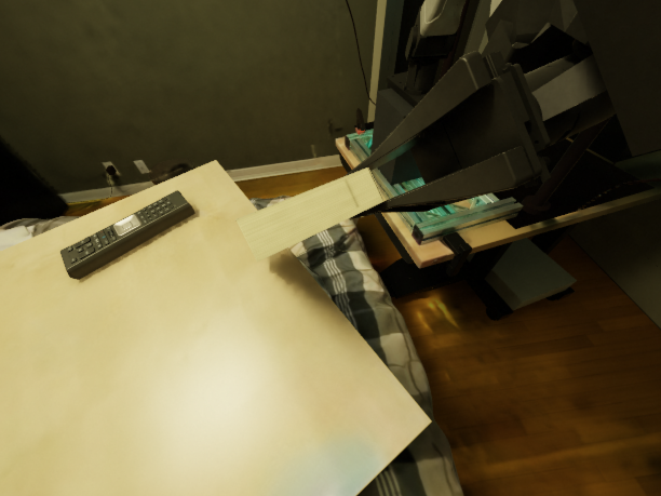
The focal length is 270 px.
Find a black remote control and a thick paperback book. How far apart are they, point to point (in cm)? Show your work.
Black remote control: at (88, 257), depth ≈ 37.5 cm
Thick paperback book: at (314, 218), depth ≈ 19.2 cm
Offset in the image plane ≈ 32.0 cm
Depth offset = 37.5 - 19.2 = 18.3 cm
Straight-line distance = sqrt(offset in the image plane^2 + depth offset^2) = sqrt(32.0^2 + 18.3^2) = 36.9 cm
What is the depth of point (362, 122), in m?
0.913
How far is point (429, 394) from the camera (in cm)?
70.7
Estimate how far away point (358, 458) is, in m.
0.240
